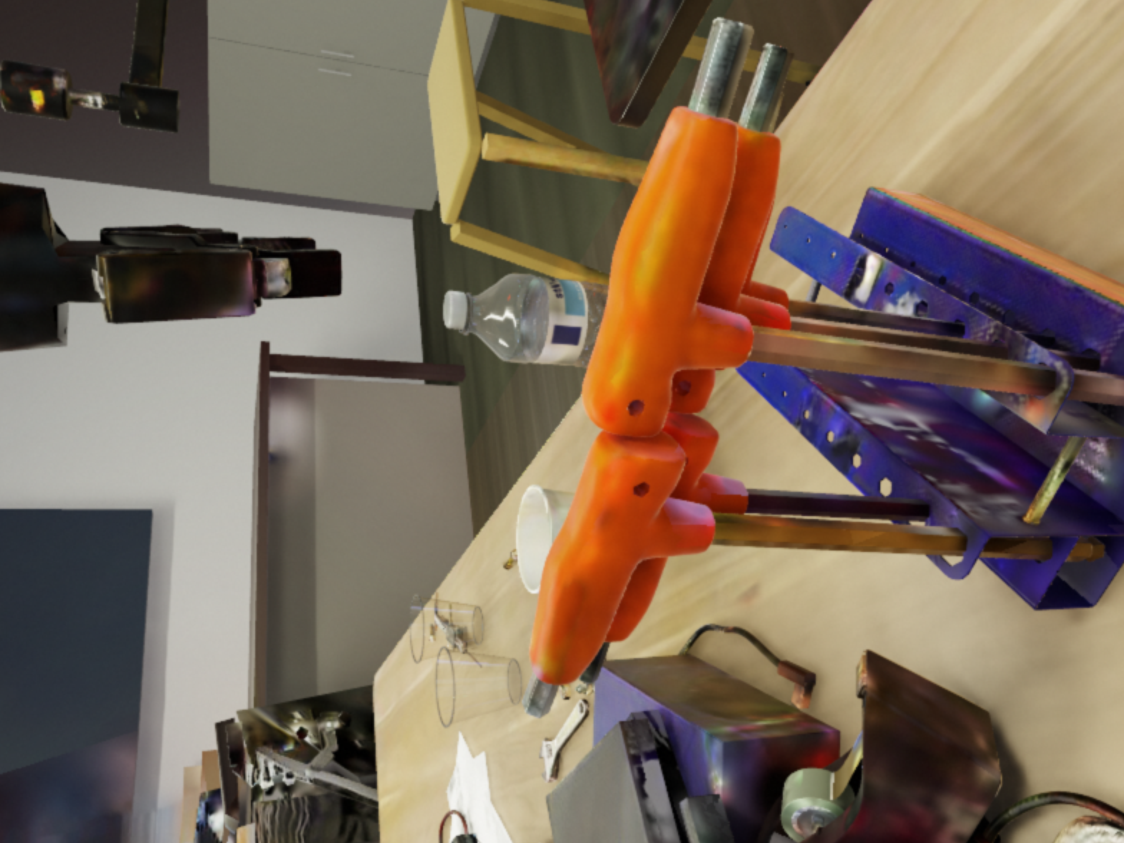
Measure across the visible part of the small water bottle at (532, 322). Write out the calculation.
Actual span ≈ 6.1 cm
Endpoints: (527, 362), (538, 277)
Span in the image = sqrt((538 - 527)^2 + (362 - 277)^2) = 86 px
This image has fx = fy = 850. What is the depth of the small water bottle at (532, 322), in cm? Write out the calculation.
Depth = focal length * actual span / span in the image = 850 * 6.1 / 86 = 60.3 cm
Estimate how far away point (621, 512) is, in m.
0.253
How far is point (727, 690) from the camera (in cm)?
57.4
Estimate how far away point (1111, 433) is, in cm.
30.4
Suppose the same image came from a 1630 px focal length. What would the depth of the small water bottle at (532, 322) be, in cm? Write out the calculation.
Depth = focal length * actual span / span in the image = 1630 * 6.1 / 86 = 115.6 cm
